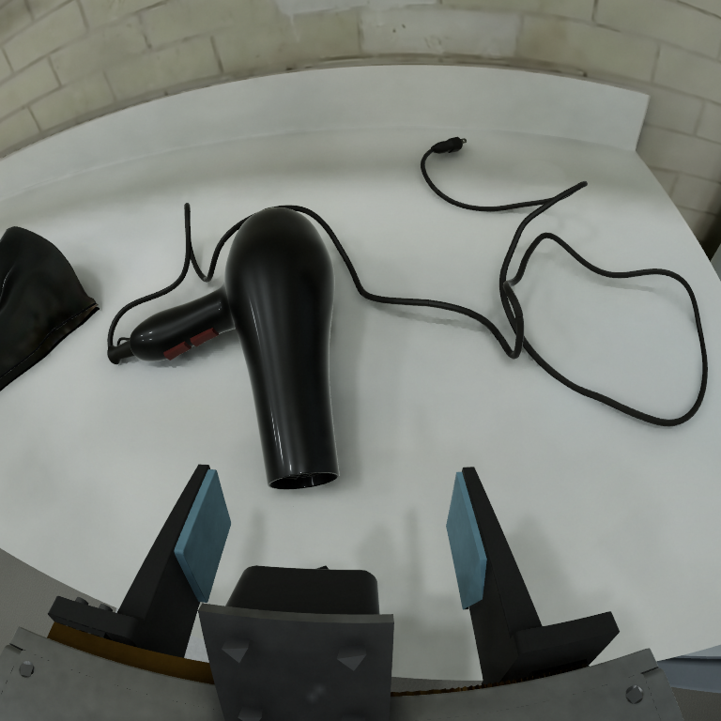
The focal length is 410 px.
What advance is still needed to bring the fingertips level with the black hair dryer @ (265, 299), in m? Roughly 0.145m.
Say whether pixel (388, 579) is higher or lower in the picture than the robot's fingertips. In the picture, pixel (388, 579) appears lower than the robot's fingertips.
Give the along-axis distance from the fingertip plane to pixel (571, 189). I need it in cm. Approx. 23.5cm.
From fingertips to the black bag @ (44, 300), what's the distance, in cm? Close to 39.5cm.
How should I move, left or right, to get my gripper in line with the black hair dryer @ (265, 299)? The answer is left.
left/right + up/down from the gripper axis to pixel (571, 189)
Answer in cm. It's 19.2cm right and 10.8cm up.
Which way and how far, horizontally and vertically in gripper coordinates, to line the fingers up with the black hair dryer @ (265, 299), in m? Move 0.052m left and 0.030m up.
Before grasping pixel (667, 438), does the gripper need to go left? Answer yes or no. No
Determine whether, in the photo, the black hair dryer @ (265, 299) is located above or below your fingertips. The black hair dryer @ (265, 299) appears above the fingertips in the photo.
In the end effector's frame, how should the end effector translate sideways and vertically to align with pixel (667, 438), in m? The gripper should go 0.239m right and 0.053m down.
